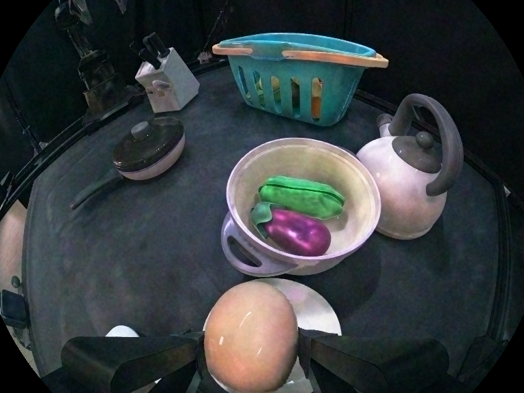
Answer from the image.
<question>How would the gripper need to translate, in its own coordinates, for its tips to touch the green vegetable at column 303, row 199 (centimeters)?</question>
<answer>3.9 cm right / 8.2 cm up / 6.8 cm forward</answer>
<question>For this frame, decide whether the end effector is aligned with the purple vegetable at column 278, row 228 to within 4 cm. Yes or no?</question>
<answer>no</answer>
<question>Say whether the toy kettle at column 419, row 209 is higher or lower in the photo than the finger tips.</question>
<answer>higher</answer>
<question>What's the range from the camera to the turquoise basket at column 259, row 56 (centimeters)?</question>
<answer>approx. 21.8 cm</answer>
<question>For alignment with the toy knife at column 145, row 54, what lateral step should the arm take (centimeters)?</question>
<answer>18.5 cm left</answer>
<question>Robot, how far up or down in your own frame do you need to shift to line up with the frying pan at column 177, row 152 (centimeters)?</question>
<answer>14.9 cm up</answer>
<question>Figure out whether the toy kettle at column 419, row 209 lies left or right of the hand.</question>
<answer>right</answer>
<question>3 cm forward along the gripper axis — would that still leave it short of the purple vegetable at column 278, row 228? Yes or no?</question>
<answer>yes</answer>
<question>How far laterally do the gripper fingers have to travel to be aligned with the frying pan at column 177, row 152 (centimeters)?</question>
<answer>10.5 cm left</answer>
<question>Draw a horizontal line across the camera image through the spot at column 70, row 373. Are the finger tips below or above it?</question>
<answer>above</answer>
